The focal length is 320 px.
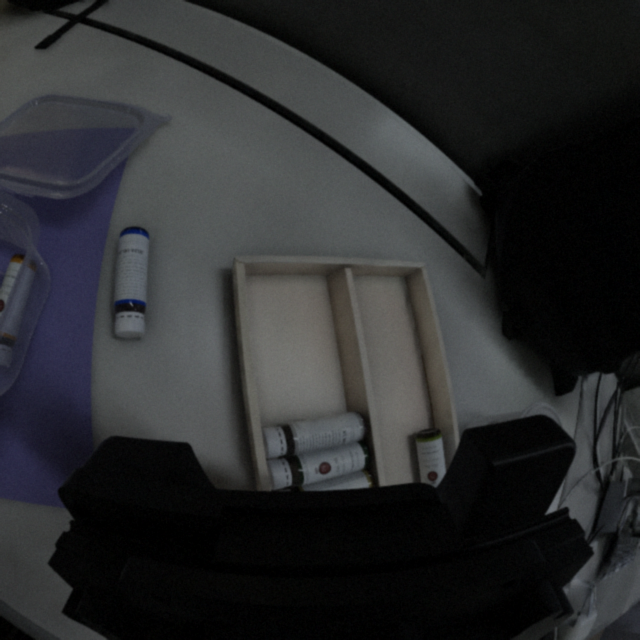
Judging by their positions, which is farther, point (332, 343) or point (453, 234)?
point (453, 234)

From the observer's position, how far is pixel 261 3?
0.31 metres

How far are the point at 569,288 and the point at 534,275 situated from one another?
0.05m

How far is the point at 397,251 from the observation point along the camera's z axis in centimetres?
31.9

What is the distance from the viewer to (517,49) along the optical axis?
239 mm

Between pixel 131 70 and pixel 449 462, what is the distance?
0.55m

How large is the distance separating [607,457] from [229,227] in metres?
0.88

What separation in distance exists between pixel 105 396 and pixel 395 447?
9.37 inches

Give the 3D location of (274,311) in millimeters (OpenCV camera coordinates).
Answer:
(-36, -7, 248)

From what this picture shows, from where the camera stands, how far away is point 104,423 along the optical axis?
17.8 cm

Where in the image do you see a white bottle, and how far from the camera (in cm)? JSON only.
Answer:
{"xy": [138, 246], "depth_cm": 19.6}

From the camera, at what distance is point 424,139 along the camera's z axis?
408 mm

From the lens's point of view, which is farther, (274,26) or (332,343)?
(274,26)

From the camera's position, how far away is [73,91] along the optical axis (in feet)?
0.69

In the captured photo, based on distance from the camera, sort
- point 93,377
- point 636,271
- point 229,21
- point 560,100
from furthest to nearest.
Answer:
point 229,21
point 560,100
point 636,271
point 93,377

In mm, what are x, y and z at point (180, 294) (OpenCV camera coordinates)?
(-105, -19, 223)

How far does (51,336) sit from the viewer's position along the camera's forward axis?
172 mm

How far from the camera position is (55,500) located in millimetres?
143
